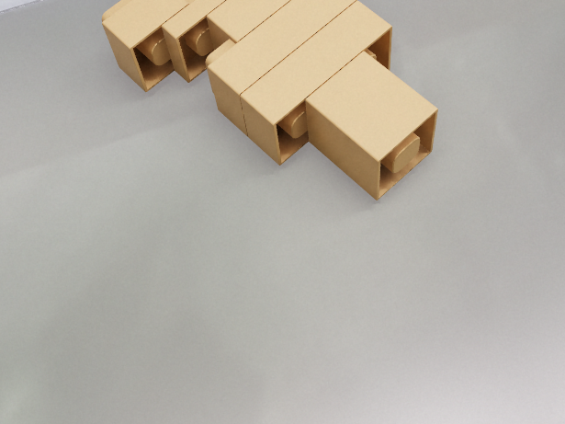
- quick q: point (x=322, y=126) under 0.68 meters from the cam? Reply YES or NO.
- YES
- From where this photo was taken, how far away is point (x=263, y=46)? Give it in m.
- I'd say 0.349 meters.
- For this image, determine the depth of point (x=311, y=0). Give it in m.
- Depth: 0.357 meters.
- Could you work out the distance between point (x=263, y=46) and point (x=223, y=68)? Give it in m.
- Roughly 0.018 meters.
